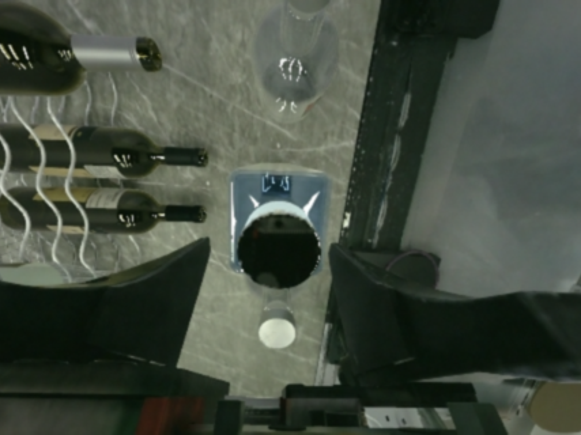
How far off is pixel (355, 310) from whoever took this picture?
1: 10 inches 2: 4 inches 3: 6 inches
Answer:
2
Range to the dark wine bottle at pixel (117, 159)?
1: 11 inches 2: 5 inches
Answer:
1
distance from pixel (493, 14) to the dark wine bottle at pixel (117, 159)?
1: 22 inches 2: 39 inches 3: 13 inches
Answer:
1
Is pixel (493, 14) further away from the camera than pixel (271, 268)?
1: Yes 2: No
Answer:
1
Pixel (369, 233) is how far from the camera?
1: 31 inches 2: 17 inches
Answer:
2
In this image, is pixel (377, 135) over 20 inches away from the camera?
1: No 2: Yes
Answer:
1
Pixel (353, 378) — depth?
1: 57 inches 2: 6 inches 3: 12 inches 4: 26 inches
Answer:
3
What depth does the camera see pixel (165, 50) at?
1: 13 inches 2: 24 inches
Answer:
1
